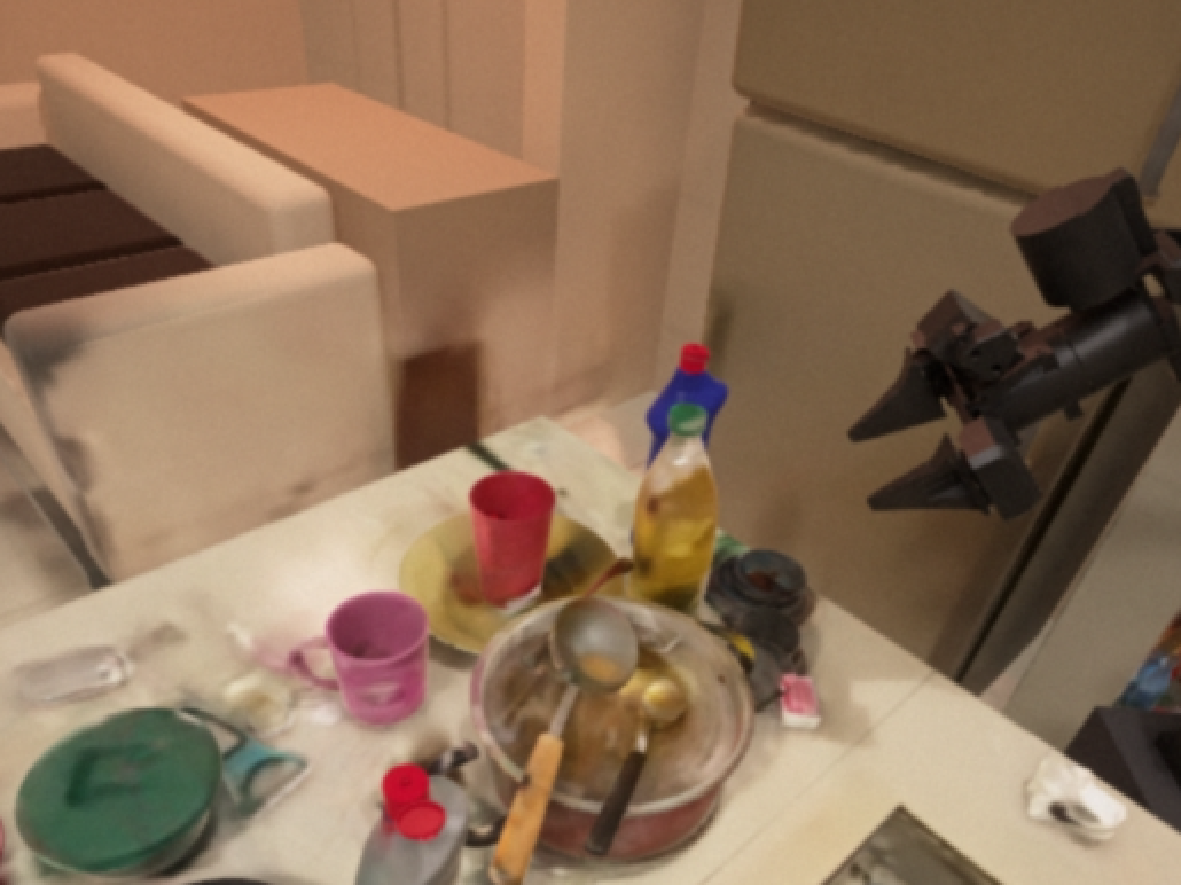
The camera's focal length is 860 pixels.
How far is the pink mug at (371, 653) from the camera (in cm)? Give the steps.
Real size ~ 10.6 cm
Opposite edges: (341, 699), (409, 596)
Apparent size = sqrt((409 - 341)**2 + (699 - 596)**2) = 123 px
Distance = focal length * real size / apparent size = 860 * 10.6 / 123 = 74.1 cm
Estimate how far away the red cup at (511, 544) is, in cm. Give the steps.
Real size ~ 13.8 cm
Opposite edges: (511, 472), (511, 609)
Apparent size = 609 - 472 = 137 px
Distance = focal length * real size / apparent size = 860 * 13.8 / 137 = 86.6 cm
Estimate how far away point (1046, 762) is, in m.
0.725
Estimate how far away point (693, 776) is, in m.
0.654
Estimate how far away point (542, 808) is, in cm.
58.3
